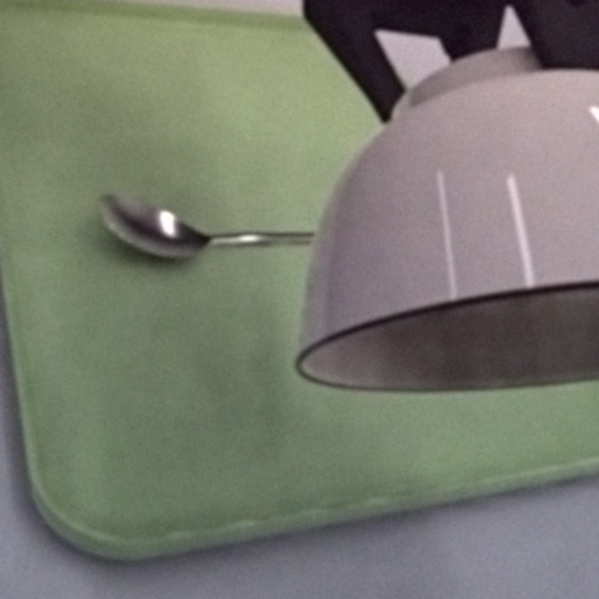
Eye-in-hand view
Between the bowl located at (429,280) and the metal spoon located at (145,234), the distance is 233 millimeters.
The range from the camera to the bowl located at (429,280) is 153 millimeters.
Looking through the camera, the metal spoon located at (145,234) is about 364 millimeters away.
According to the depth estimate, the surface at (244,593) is 258 millimeters from the camera.
